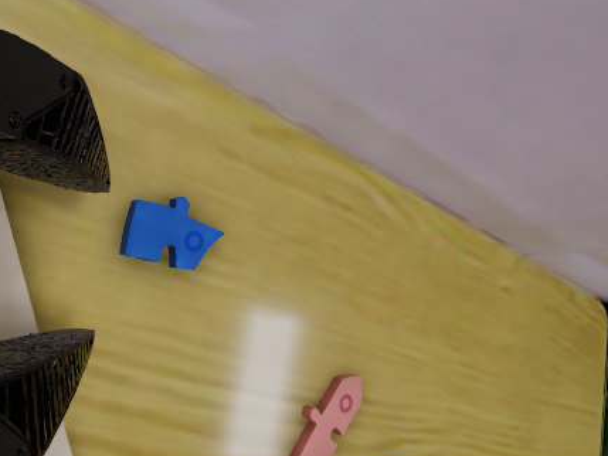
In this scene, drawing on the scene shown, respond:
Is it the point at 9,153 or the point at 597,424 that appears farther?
the point at 597,424

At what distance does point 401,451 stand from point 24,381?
0.273m

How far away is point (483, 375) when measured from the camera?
415mm

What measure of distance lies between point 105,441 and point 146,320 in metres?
0.051

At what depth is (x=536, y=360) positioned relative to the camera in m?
0.463

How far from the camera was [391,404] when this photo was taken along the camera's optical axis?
352 mm

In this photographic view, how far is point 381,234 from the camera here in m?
0.351

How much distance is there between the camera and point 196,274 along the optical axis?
0.876ft

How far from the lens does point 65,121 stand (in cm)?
14.7

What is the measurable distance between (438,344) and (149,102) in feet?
0.821

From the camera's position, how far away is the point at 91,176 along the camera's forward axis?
0.546 ft

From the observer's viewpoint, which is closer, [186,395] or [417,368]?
[186,395]

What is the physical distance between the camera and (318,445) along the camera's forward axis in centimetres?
30.4

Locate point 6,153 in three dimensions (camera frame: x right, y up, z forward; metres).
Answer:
(-0.076, 0.019, 0.138)

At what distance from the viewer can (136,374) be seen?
248mm

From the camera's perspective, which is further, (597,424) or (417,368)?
(597,424)

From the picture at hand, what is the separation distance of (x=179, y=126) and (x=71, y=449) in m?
0.146

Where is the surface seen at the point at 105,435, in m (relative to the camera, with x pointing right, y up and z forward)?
(-0.084, -0.086, 0.239)

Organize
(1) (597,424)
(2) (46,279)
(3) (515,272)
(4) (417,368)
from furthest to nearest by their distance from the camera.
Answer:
1. (1) (597,424)
2. (3) (515,272)
3. (4) (417,368)
4. (2) (46,279)

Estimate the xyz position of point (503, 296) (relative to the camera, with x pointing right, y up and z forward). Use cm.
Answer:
(15.4, -5.2, 43.6)

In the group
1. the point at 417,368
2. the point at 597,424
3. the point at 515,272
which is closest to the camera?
the point at 417,368

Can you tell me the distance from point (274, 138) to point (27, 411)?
19.2cm

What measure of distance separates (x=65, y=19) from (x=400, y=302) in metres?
0.252
